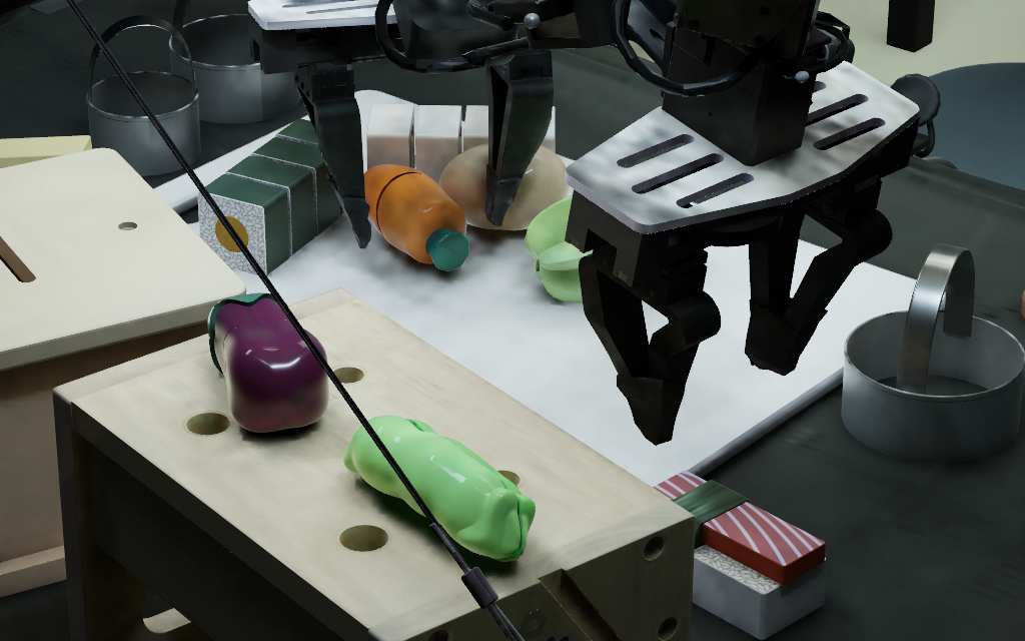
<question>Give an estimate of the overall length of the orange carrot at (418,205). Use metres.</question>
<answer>That's around 0.05 m.</answer>
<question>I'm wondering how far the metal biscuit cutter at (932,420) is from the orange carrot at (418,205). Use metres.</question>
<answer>Close to 0.27 m.</answer>
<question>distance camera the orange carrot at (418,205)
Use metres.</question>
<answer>Estimated at 1.44 m.</answer>
